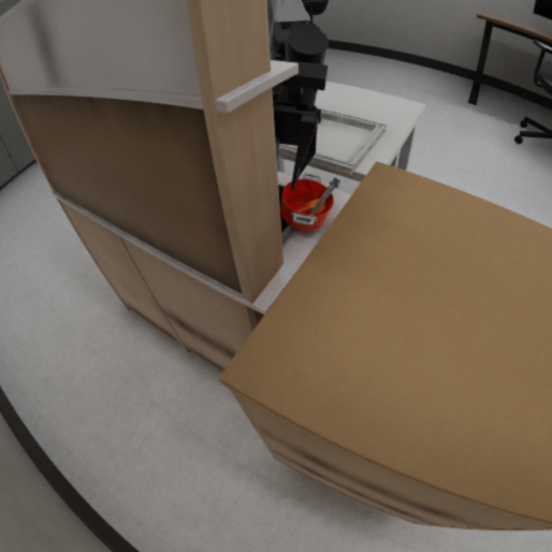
### point (304, 131) or point (187, 91) nearer to camera
point (187, 91)

### For point (43, 270) and point (467, 277), which is farther from the camera?
point (43, 270)

### Quick one: depth of point (18, 352)?
100.5 centimetres

### Camera distance of point (180, 172)?
34.8 centimetres

